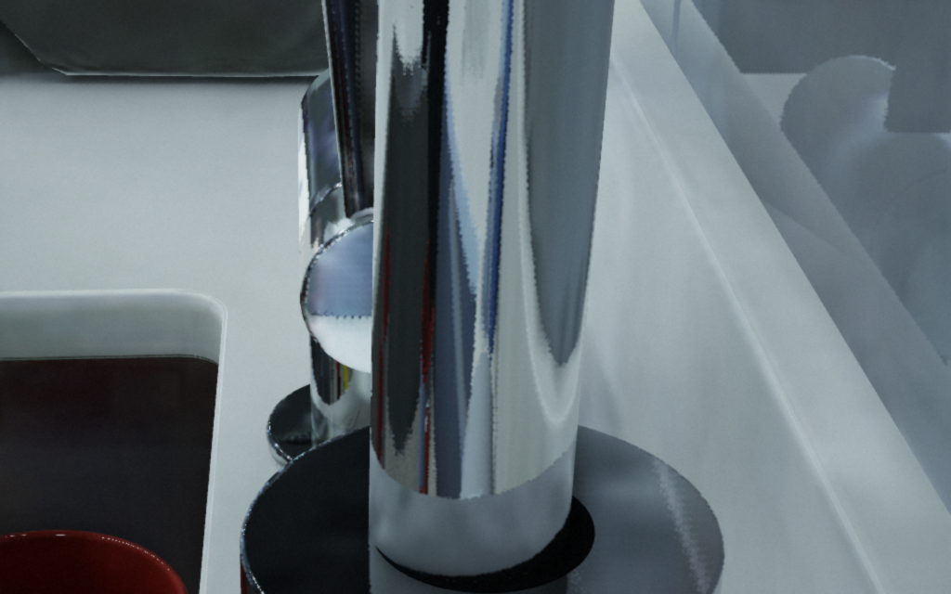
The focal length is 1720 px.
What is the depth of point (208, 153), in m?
0.582
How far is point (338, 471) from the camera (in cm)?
20.3
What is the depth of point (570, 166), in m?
0.163
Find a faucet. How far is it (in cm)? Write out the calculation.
Location: (501, 309)
Endpoints: (372, 288), (588, 292)
Size in the image = sqrt((588 - 372)^2 + (292 - 288)^2) = 216 px
Physical size: about 2.2 cm
Distance = focal length * physical size / size in the image = 1720 * 2.2 / 216 = 17.5 cm
